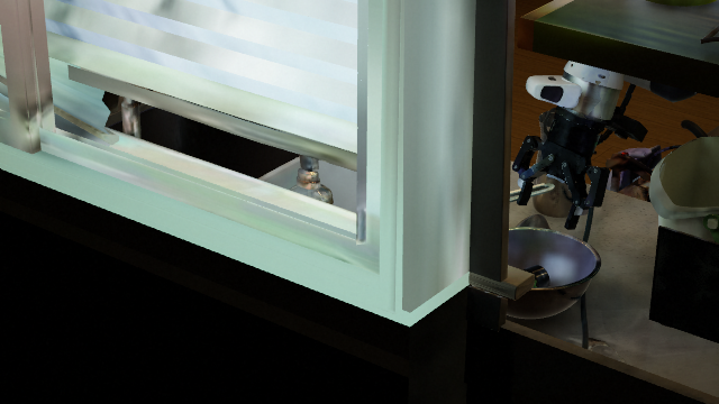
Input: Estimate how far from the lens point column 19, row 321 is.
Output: 8.7 ft
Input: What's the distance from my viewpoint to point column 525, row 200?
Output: 7.2 ft
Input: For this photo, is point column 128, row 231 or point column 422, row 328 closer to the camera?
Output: Point column 422, row 328
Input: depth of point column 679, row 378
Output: 6.6 ft
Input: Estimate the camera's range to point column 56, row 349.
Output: 8.6 ft
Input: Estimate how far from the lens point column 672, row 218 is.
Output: 6.6 ft
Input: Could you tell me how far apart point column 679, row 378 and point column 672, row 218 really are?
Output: 0.7 ft
